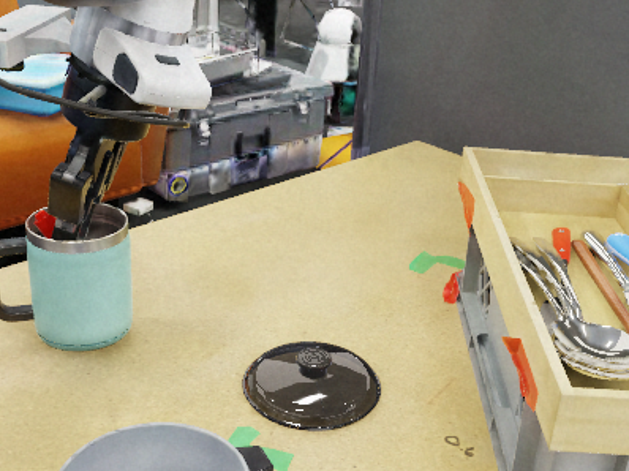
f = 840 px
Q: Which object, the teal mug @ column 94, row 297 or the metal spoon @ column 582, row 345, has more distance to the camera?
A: teal mug
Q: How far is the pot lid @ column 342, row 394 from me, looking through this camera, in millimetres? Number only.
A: 712
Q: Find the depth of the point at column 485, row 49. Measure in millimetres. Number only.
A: 1278
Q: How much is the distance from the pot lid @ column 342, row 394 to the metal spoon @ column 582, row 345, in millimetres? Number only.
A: 217
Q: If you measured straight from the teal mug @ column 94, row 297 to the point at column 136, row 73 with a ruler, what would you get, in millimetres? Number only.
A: 223
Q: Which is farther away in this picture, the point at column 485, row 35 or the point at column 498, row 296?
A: point at column 485, row 35
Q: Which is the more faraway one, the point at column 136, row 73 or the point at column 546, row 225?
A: point at column 546, row 225
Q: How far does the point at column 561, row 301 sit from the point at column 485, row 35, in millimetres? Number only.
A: 736
